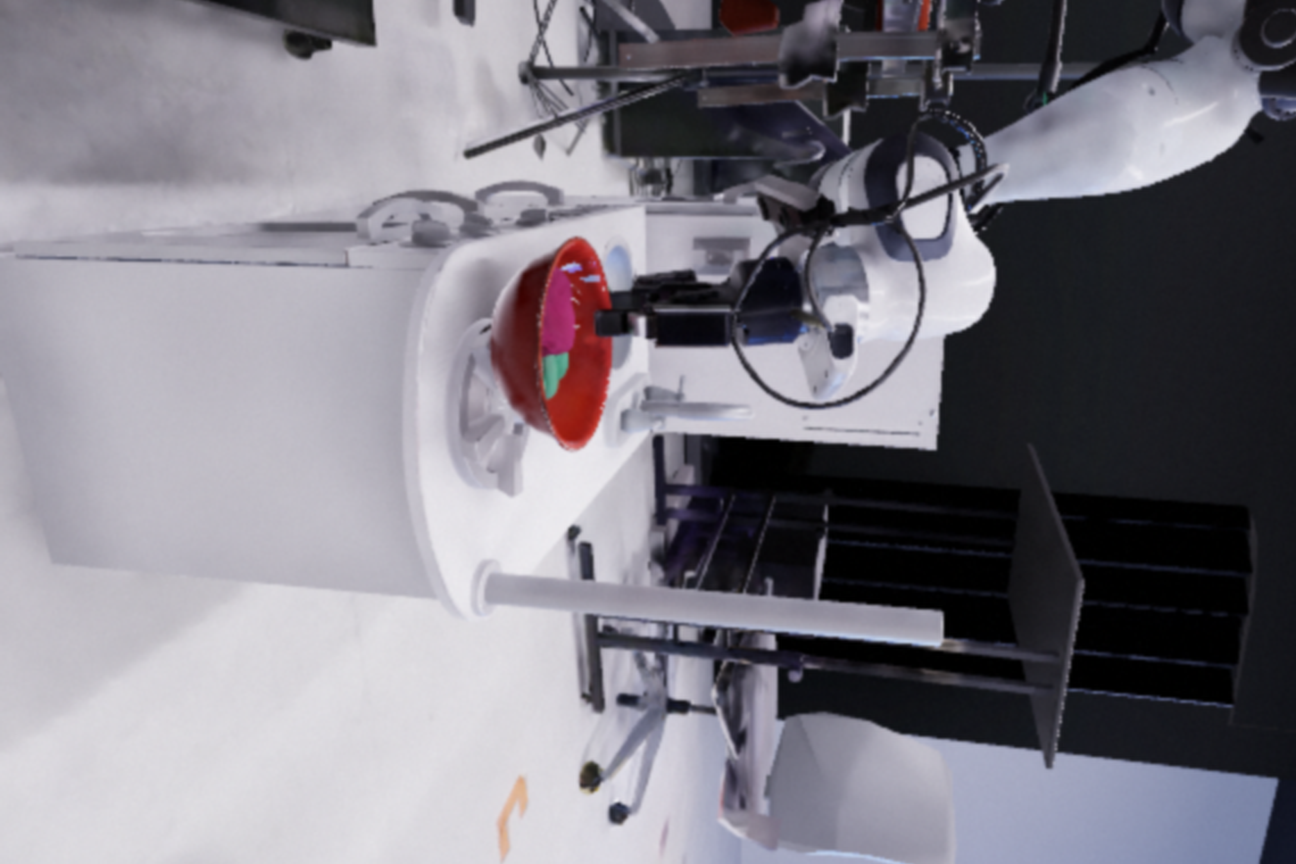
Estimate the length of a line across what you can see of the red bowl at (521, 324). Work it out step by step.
Physical span ≈ 13.1 cm
Edges: (550, 250), (550, 438)
Span in the image = 438 - 250 = 188 px
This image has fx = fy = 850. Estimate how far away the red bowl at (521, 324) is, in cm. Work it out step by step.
Depth = focal length * physical span / span in the image = 850 * 13.1 / 188 = 59.2 cm
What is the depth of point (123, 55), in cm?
82.4
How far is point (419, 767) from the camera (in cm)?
145.8
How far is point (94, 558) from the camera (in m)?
0.769
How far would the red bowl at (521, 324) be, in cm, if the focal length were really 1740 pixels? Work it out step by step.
Depth = focal length * physical span / span in the image = 1740 * 13.1 / 188 = 121.2 cm
